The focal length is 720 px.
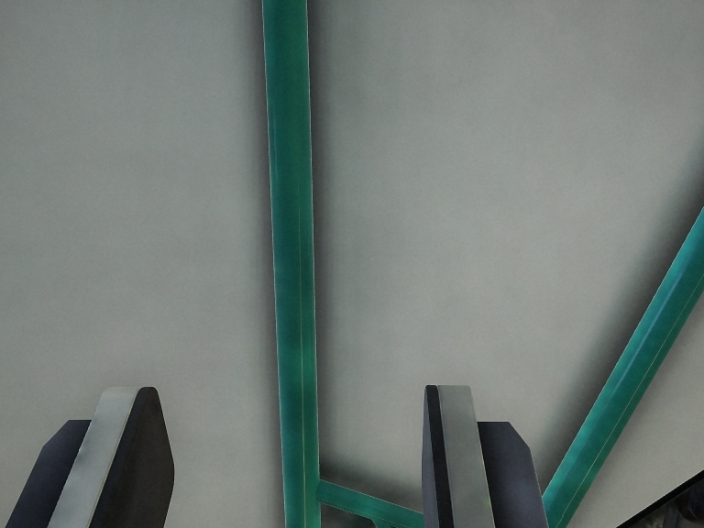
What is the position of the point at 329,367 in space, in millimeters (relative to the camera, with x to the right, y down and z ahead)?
(-5, 23, 162)

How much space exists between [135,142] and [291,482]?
0.080 meters

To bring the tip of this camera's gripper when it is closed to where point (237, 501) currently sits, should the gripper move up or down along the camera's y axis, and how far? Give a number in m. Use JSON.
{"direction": "down", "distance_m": 0.033}

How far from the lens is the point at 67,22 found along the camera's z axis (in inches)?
5.54

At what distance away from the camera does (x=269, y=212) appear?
0.497ft

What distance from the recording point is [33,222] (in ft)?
0.502

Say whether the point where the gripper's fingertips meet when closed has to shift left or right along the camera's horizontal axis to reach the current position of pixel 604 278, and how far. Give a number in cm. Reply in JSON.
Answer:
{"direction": "right", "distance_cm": 6.3}

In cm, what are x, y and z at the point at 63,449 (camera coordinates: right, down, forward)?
(-3.8, 2.4, 9.7)

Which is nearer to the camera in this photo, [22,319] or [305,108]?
[305,108]

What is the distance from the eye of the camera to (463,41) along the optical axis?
5.53 inches

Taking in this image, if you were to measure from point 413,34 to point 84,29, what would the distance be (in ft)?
0.208

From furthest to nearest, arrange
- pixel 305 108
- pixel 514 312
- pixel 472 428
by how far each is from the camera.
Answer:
pixel 514 312 → pixel 305 108 → pixel 472 428

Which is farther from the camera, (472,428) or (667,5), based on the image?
(667,5)

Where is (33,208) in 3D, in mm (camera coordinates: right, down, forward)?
(-66, -11, 152)

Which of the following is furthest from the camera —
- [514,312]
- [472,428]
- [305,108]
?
[514,312]

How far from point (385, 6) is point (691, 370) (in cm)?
10.4

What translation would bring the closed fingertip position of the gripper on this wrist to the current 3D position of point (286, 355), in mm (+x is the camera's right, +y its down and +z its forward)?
(-6, -4, 42)

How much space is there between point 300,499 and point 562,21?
0.376 feet

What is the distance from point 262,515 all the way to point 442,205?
8.6 centimetres

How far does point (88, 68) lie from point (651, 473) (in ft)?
0.501

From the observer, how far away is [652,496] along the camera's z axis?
0.171m

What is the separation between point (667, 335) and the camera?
0.147 meters

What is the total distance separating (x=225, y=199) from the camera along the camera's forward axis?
0.151 metres

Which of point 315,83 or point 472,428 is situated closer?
point 472,428

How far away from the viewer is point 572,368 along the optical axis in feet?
0.529

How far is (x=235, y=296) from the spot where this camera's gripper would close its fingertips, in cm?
5.3

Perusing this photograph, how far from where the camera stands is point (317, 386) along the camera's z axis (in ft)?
0.536
